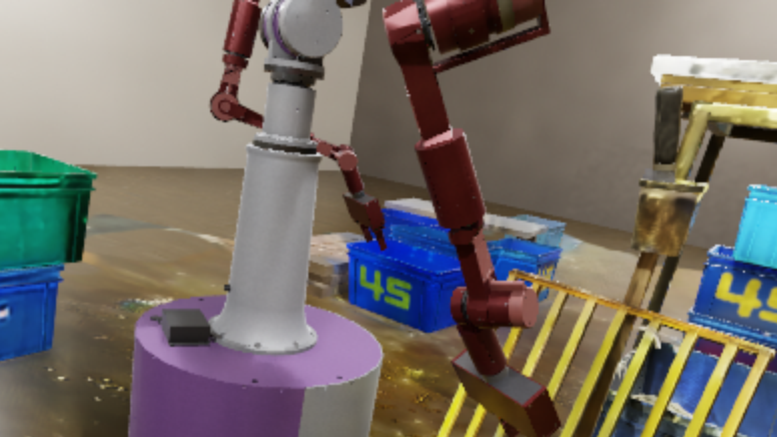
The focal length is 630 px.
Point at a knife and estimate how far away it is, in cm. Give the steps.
Pixel: (667, 129)
Opposite edges: (658, 180), (672, 86)
Size in pixels = √((672 - 658)² + (180 - 86)²) = 95 px
Physical size ≈ 14.0 cm
Depth = focal length · physical size / size in pixels = 630 · 14.0 / 95 = 92.8 cm
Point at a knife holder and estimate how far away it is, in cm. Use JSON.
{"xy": [659, 201], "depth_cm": 98.2}
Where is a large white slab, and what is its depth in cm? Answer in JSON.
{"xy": [751, 67], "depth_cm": 95.8}
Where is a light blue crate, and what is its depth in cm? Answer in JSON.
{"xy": [771, 227], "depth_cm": 219.2}
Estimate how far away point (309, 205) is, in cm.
131.5
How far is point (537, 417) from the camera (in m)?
0.872
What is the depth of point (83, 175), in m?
1.845
